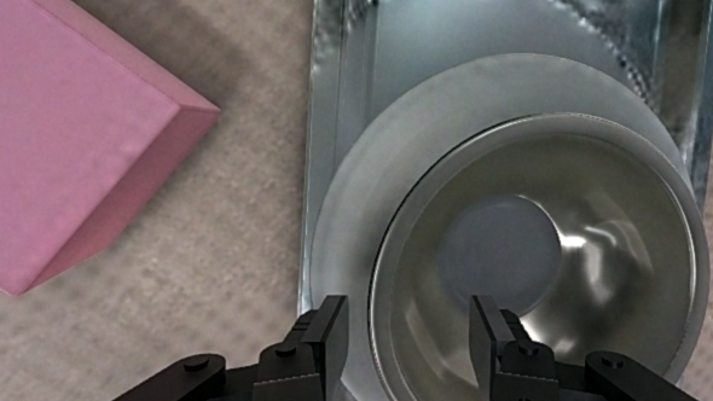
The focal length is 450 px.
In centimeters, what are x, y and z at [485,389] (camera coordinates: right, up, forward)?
(3.7, -5.2, 12.2)

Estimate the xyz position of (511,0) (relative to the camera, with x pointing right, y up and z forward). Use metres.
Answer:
(0.073, 0.092, 0.190)

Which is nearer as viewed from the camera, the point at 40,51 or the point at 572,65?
the point at 40,51

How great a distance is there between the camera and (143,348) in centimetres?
21.0

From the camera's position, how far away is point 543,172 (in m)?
0.191

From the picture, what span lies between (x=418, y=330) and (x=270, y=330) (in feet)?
0.219

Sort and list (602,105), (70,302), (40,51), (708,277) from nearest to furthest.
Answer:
(40,51) → (708,277) → (602,105) → (70,302)

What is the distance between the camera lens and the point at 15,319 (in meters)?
0.206

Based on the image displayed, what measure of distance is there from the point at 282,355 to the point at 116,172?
0.075m

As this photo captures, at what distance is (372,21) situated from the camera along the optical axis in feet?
0.620

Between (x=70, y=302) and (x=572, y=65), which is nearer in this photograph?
(x=572, y=65)

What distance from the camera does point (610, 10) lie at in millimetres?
193

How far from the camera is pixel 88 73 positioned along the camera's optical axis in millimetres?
138

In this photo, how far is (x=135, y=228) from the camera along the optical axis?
0.202 metres

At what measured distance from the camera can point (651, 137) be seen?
184 mm

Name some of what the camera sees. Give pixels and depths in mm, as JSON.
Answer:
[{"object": "pink cube", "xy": [58, 108], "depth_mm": 139}]

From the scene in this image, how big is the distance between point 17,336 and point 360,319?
0.443 ft

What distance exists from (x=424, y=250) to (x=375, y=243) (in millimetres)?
22
